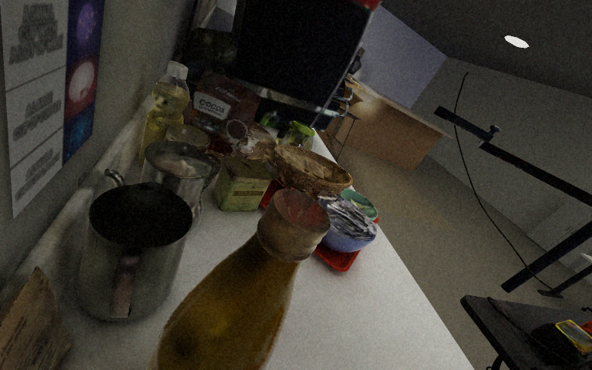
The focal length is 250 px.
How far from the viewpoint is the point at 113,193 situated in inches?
10.53

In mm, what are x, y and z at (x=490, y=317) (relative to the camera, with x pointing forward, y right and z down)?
(603, 467, 317)

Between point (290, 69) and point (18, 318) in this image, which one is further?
point (290, 69)

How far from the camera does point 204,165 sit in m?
0.368

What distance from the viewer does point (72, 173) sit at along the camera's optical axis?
250mm

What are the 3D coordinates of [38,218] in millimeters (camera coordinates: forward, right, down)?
(208, -213, 28)

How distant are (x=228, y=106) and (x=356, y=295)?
0.519 meters

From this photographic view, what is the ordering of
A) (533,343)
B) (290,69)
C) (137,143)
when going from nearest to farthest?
1. (137,143)
2. (533,343)
3. (290,69)

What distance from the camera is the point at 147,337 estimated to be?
0.919 feet

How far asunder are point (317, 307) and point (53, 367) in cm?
32.0

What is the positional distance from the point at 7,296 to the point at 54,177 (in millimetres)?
93

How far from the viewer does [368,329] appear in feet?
1.417

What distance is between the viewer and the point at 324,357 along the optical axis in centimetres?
35.6

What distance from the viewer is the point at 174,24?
24.54 inches

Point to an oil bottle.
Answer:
(167,102)

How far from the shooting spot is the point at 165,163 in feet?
1.086

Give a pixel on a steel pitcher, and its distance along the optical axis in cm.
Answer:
[147, 269], 24.7 cm

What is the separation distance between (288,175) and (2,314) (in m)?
0.477

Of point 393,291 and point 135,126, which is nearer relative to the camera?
point 135,126
